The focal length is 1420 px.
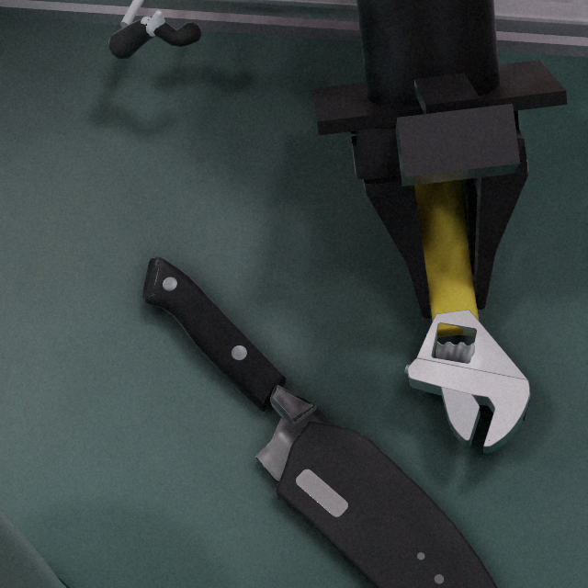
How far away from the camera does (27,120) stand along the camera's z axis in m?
0.734

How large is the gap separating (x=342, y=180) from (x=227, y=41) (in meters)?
0.105

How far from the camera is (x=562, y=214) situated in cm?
68.3

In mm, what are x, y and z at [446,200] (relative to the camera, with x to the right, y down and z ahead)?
(70, -43, 651)

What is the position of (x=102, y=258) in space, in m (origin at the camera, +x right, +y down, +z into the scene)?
(-0.094, -0.017, 0.695)

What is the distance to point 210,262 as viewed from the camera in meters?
0.689

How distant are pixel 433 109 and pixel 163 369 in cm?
21.0

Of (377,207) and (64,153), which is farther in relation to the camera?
(64,153)

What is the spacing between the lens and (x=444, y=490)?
0.629 metres

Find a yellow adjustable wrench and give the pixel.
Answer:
(488,371)

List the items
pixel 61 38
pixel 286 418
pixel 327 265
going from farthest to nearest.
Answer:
pixel 61 38 > pixel 327 265 > pixel 286 418

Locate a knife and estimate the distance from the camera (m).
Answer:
(314, 449), 0.632 m

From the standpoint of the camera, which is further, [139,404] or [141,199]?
[141,199]

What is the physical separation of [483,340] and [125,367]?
0.170 metres

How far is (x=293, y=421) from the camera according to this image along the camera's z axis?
637 mm

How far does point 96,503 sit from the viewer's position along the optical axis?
0.641 metres

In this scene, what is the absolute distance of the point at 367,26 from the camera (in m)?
0.588

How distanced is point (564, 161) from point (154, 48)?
0.726ft

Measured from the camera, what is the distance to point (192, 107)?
0.728 m
